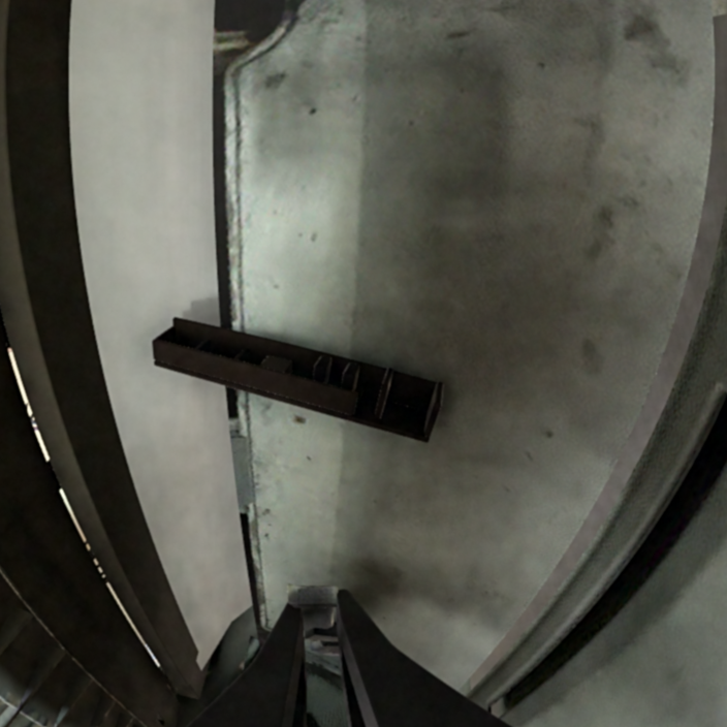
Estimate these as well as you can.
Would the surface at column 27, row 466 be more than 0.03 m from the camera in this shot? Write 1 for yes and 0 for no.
1

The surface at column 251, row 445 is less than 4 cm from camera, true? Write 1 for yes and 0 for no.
0

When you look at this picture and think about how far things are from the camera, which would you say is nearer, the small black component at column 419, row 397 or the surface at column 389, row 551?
small black component at column 419, row 397

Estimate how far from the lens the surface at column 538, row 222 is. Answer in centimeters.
6.7

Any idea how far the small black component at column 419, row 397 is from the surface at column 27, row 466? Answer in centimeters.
8.2

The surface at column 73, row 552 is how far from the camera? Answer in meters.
0.075

